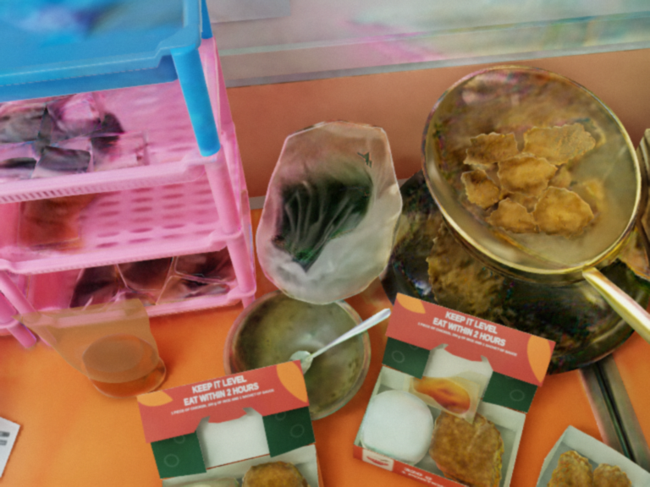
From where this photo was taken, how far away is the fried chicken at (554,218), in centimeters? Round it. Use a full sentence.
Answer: The photo places the fried chicken at (554,218) at a depth of 90 cm.
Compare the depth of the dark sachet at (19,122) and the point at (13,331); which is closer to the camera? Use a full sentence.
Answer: For the dark sachet at (19,122) versus the point at (13,331), closer to the camera is the dark sachet at (19,122).
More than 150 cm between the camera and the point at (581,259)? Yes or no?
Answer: no
